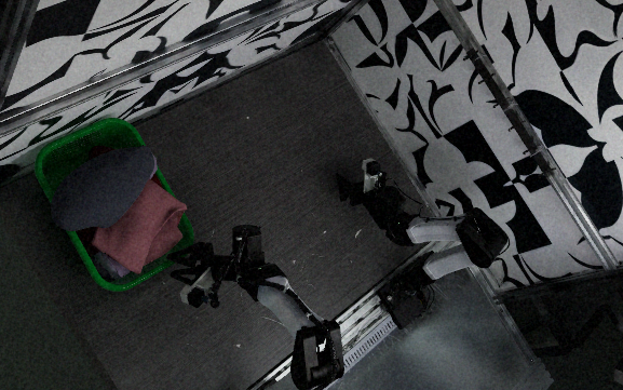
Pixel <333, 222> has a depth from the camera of 2.08m.
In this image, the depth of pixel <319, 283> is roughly 1.99m.
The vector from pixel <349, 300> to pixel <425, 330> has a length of 0.27m.
